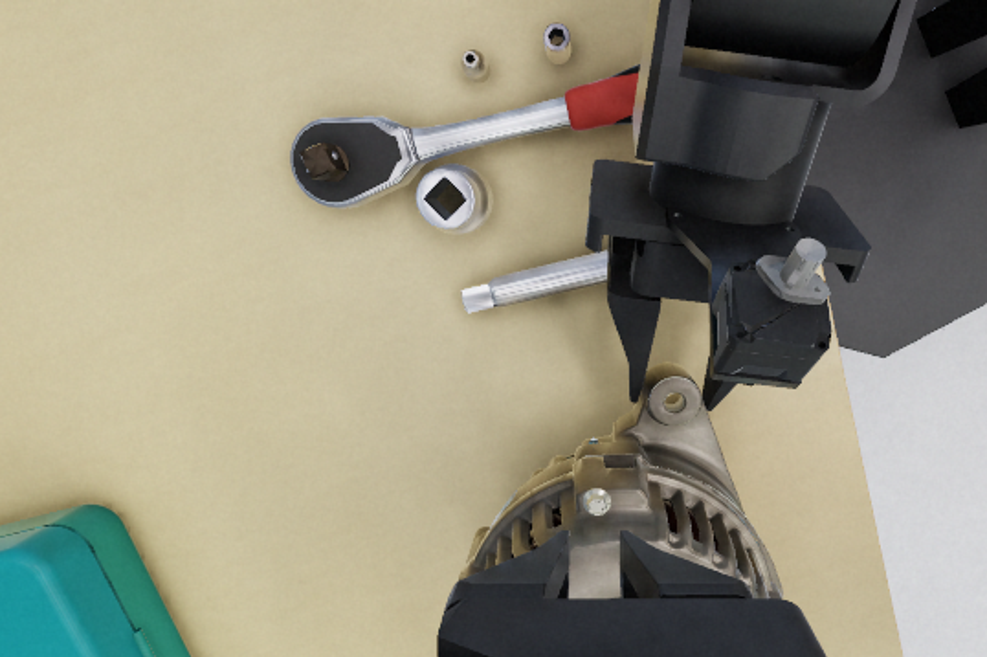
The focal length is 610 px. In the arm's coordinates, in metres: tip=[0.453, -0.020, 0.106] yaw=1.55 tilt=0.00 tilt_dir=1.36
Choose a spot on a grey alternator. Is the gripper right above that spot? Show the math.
Grey alternator: pixel (694, 456)
Going straight down, the gripper lands at: (593, 508)
Offset right in the picture ~ 0.048 m
Offset up in the picture ~ -0.005 m (as if seen from straight overhead; perspective puts the point's pixel above the landing spot)
Picture right, in the arm's axes = (cos(yaw), sin(yaw)) = (cos(1.55), sin(1.55)) = (0.021, 1.000)
Picture up, in the arm's axes = (-sin(yaw), cos(yaw)) = (-1.000, 0.021)
Move = offset right * picture right + offset up * picture up = 0.048 * (0.021, 1.000) + (-0.005) * (-1.000, 0.021) = (0.006, 0.048) m
New position = tip + move = (0.453, -0.020) + (0.006, 0.048) = (0.459, 0.028) m
Distance to move = sqrt(0.006**2 + 0.048**2) = 0.048 m
Lined up (within 0.02 m)? 0.048 >= 0.02, so no
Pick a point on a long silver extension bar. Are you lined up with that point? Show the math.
Long silver extension bar: pixel (505, 289)
Going straight down, the gripper lands at: (593, 508)
Offset right in the picture ~ -0.042 m
Offset up in the picture ~ 0.067 m
Picture right, in the arm's axes = (cos(yaw), sin(yaw)) = (cos(1.55), sin(1.55)) = (0.021, 1.000)
Picture up, in the arm's axes = (-sin(yaw), cos(yaw)) = (-1.000, 0.021)
Move = offset right * picture right + offset up * picture up = -0.042 * (0.021, 1.000) + 0.067 * (-1.000, 0.021) = (-0.068, -0.041) m
New position = tip + move = (0.453, -0.020) + (-0.068, -0.041) = (0.385, -0.061) m
Distance to move = sqrt((-0.068)**2 + (-0.041)**2) = 0.079 m
Lined up (within 0.02 m)? 0.079 >= 0.02, so no
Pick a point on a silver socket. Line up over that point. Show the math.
Silver socket: pixel (472, 195)
Going straight down, the gripper lands at: (593, 508)
Offset right in the picture ~ -0.053 m
Offset up in the picture ~ 0.113 m
Picture right, in the arm's axes = (cos(yaw), sin(yaw)) = (cos(1.55), sin(1.55)) = (0.021, 1.000)
Picture up, in the arm's axes = (-sin(yaw), cos(yaw)) = (-1.000, 0.021)
Move = offset right * picture right + offset up * picture up = -0.053 * (0.021, 1.000) + 0.113 * (-1.000, 0.021) = (-0.114, -0.051) m
New position = tip + move = (0.453, -0.020) + (-0.114, -0.051) = (0.339, -0.071) m
Distance to move = sqrt((-0.114)**2 + (-0.051)**2) = 0.125 m
Lined up before moving (within 0.02 m)? 0.125 >= 0.02, so no
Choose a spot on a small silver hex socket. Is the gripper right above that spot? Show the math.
Small silver hex socket: pixel (556, 28)
Going straight down, the gripper lands at: (593, 508)
Offset right in the picture ~ -0.015 m
Offset up in the picture ~ 0.184 m
Picture right, in the arm's axes = (cos(yaw), sin(yaw)) = (cos(1.55), sin(1.55)) = (0.021, 1.000)
Picture up, in the arm's axes = (-sin(yaw), cos(yaw)) = (-1.000, 0.021)
Move = offset right * picture right + offset up * picture up = -0.015 * (0.021, 1.000) + 0.184 * (-1.000, 0.021) = (-0.184, -0.011) m
New position = tip + move = (0.453, -0.020) + (-0.184, -0.011) = (0.269, -0.031) m
Distance to move = sqrt((-0.184)**2 + (-0.011)**2) = 0.184 m
Lined up (within 0.02 m)? 0.184 >= 0.02, so no
